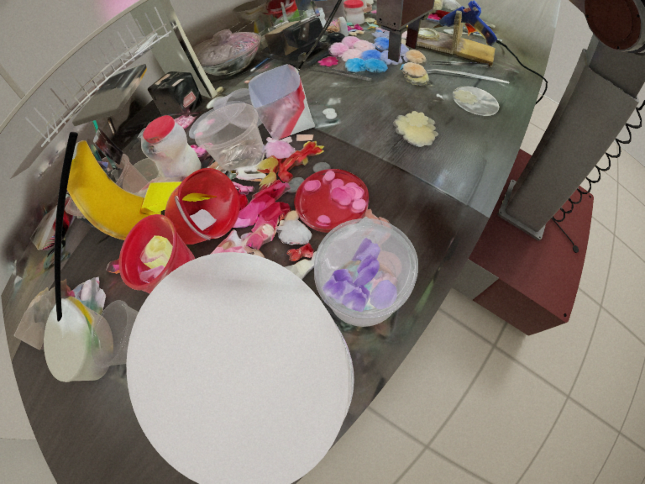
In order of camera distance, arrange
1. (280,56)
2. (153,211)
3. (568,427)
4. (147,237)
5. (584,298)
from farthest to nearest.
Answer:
(584,298) > (568,427) > (280,56) > (153,211) > (147,237)

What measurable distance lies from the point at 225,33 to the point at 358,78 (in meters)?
0.347

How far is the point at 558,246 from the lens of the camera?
0.733 m

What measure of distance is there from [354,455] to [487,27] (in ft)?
4.351

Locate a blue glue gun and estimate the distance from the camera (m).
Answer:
(471, 20), 0.452 m

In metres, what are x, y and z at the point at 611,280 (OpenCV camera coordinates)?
(1.415, 0.187, 0.886)

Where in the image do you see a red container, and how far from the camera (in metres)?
[215,224], 0.406 metres

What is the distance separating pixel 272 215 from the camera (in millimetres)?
389

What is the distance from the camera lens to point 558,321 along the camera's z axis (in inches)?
25.81

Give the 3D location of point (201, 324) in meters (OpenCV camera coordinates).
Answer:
(-0.098, 0.068, 0.214)

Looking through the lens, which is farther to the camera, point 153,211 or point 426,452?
point 426,452

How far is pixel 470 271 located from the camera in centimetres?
81.8

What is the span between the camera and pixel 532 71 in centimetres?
47.3

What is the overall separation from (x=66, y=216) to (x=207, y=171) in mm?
431

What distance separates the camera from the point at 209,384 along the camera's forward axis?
0.193 metres

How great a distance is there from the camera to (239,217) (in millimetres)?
400

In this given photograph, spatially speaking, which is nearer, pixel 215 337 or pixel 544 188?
pixel 215 337

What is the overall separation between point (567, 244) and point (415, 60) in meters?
0.776

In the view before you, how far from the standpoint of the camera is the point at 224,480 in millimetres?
158
